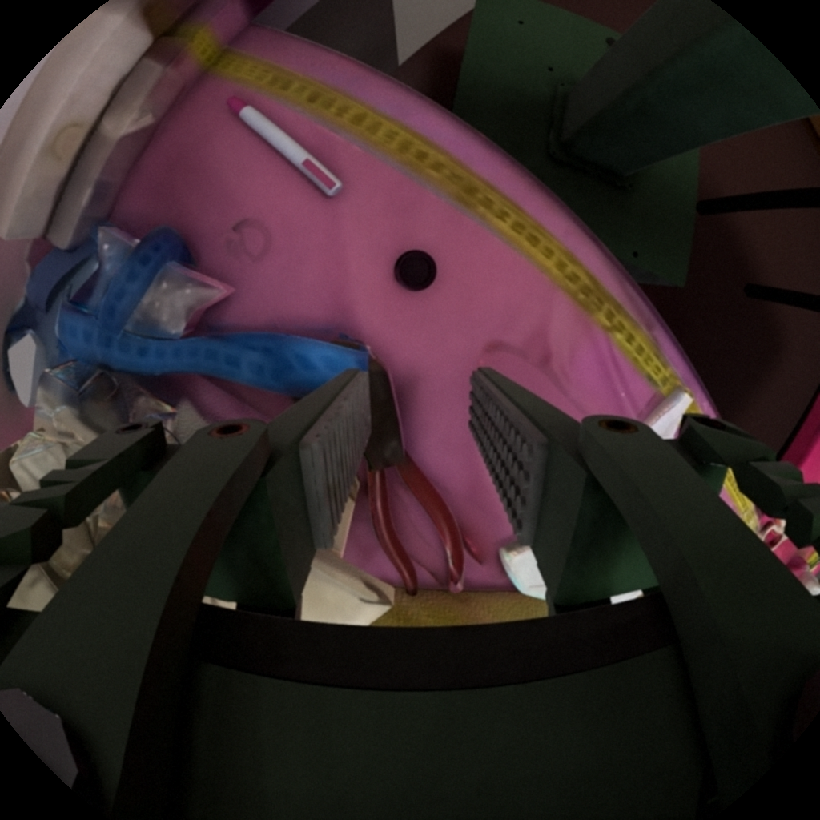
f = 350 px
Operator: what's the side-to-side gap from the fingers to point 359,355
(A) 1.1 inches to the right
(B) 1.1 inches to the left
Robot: (B)
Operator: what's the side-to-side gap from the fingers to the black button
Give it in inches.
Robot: 0.2 inches to the left.
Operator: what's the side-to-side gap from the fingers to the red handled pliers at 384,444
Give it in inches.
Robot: 0.7 inches to the left.
